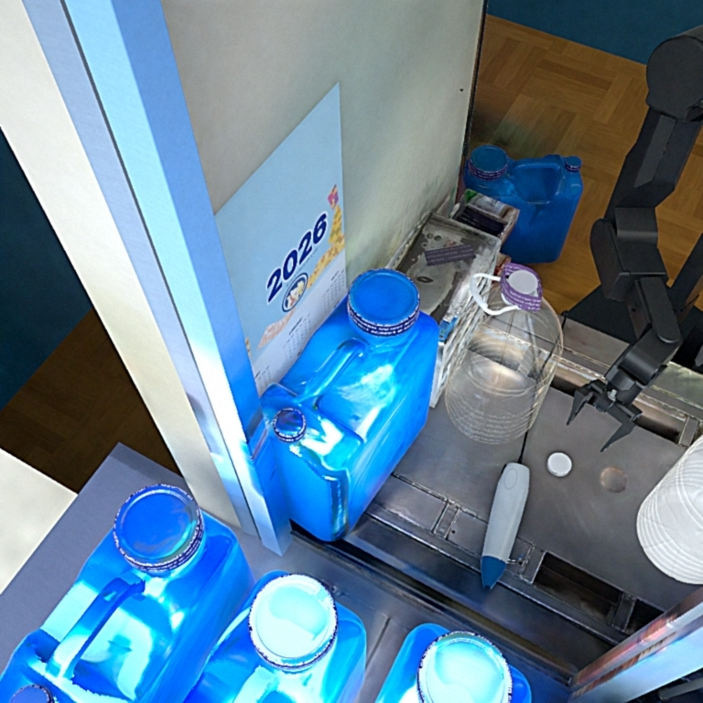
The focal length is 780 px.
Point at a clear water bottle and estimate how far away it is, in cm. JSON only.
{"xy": [529, 342], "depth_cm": 129.0}
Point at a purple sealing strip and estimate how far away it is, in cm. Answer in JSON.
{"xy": [436, 255], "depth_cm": 150.3}
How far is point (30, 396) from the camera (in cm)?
239.9
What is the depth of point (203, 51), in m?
0.714
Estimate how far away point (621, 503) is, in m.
1.490
